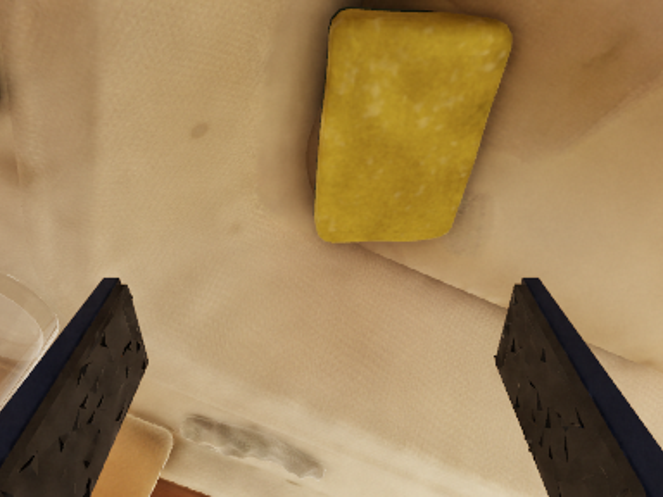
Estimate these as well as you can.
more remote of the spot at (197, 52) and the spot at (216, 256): spot at (216, 256)
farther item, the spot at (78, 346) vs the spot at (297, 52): spot at (297, 52)
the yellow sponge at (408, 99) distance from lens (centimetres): 20.8
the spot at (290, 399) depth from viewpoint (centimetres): 25.7
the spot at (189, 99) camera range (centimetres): 18.5
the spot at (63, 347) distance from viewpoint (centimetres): 9.0
